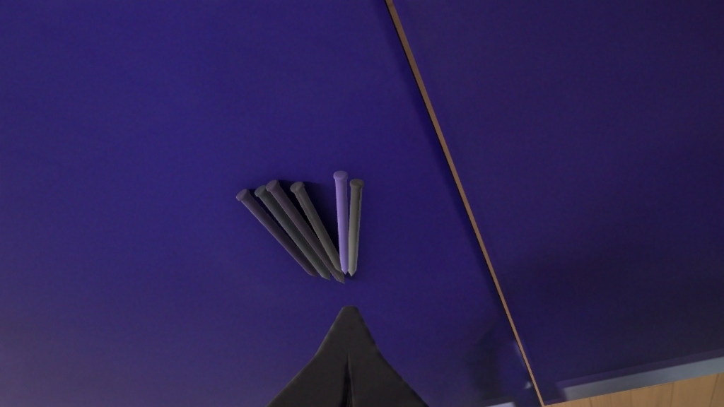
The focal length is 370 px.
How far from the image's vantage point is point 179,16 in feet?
0.322

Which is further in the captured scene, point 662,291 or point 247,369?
point 247,369

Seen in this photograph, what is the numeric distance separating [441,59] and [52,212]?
15.1cm

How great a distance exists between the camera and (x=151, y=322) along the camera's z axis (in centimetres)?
18.4

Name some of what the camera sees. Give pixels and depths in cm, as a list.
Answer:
- nail [355,201]: 13.1 cm

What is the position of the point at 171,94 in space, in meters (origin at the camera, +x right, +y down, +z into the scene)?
(-0.058, -0.033, 0.111)

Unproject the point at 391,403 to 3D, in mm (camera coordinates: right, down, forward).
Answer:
(5, 35, 64)

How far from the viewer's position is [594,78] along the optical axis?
0.357 feet

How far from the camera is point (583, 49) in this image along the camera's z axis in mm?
104

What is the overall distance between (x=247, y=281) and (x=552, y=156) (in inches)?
5.24

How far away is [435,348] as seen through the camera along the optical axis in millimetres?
201

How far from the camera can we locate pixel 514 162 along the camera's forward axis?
4.99 inches

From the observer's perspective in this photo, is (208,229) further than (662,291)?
No

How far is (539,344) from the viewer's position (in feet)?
0.651

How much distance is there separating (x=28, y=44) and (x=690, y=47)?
0.185 m

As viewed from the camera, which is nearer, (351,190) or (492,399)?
(351,190)

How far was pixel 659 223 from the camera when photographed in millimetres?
145

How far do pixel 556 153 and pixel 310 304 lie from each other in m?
0.123
